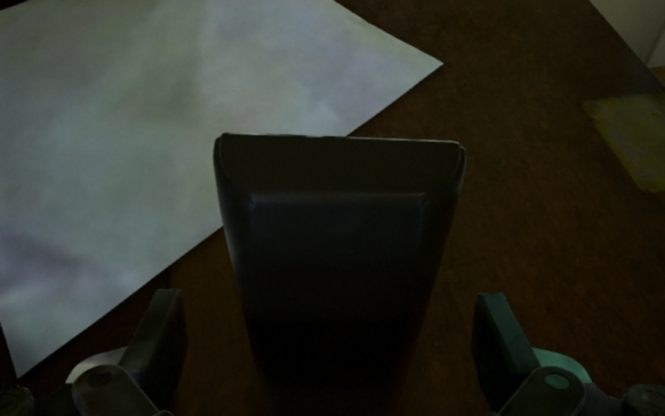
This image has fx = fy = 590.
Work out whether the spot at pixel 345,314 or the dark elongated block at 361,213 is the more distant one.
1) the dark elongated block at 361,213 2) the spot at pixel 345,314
2)
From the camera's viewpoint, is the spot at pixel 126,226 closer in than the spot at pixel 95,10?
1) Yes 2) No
1)
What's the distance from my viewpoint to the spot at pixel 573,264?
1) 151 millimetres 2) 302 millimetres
2)
